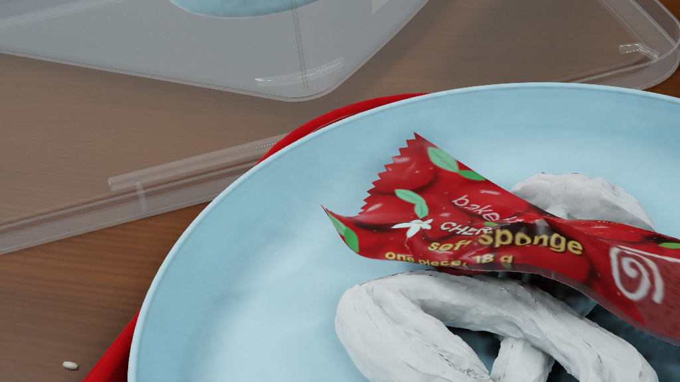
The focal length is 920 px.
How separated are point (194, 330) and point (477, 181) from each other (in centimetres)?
8.7

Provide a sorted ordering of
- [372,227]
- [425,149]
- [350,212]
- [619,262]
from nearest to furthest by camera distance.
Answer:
[619,262]
[372,227]
[425,149]
[350,212]

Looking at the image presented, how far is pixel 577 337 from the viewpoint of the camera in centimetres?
20.3

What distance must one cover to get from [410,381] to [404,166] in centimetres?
7.6

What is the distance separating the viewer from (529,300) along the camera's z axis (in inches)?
8.48

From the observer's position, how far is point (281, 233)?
274 mm

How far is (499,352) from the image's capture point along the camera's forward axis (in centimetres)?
22.2

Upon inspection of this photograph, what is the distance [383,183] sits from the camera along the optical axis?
0.26 metres

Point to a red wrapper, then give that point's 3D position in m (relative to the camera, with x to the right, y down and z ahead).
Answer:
(431, 216), at (0.023, 0.007, 0.237)

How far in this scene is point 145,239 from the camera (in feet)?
0.98

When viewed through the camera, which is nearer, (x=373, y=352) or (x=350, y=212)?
(x=373, y=352)

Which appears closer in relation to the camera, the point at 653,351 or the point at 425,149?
the point at 653,351

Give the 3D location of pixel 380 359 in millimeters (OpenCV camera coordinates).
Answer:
(9, 38, 207)

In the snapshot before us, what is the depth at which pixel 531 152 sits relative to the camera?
0.29 m

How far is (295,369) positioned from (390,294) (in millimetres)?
35

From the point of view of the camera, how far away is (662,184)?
270 millimetres

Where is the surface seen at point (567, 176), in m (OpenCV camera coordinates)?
(0.061, -0.004, 0.249)
